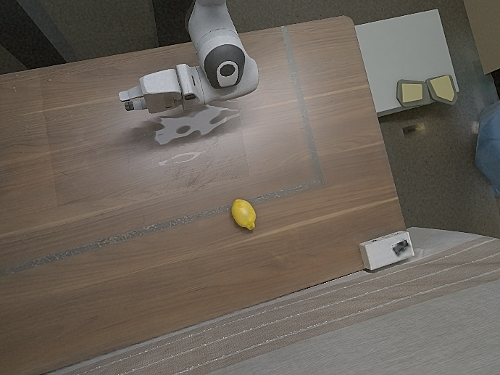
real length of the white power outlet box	6 in
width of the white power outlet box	3 in
